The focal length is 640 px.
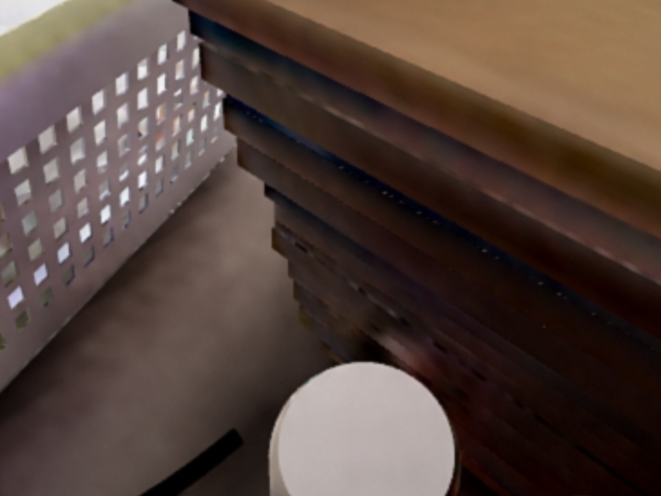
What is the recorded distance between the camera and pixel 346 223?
0.376ft

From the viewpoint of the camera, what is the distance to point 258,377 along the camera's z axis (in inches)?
8.11

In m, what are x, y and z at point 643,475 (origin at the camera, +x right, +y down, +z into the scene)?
(0.053, 0.039, 0.113)

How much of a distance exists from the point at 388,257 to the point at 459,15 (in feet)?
0.14

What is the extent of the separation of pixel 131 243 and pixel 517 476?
6.06 inches

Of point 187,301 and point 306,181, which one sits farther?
point 187,301

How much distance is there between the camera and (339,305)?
157 millimetres

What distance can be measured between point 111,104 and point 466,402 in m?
0.13

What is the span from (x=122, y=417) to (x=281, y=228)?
8.4 centimetres

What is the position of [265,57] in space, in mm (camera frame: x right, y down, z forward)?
(-10, -30, 99)

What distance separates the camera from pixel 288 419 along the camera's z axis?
85mm

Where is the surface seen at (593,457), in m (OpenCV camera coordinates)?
(0.047, 0.038, 0.119)

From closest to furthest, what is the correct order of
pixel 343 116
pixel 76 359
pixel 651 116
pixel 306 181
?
pixel 651 116
pixel 343 116
pixel 306 181
pixel 76 359

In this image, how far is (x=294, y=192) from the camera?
121mm

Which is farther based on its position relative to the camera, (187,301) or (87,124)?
(187,301)

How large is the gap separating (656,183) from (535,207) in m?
0.02

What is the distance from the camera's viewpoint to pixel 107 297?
22.8 cm

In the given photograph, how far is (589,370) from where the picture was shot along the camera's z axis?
9.2 centimetres

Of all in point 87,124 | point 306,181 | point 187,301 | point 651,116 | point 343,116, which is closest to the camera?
point 651,116

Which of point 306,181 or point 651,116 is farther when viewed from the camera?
point 306,181

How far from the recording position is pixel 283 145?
116 millimetres

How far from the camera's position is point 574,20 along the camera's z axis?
0.09 metres
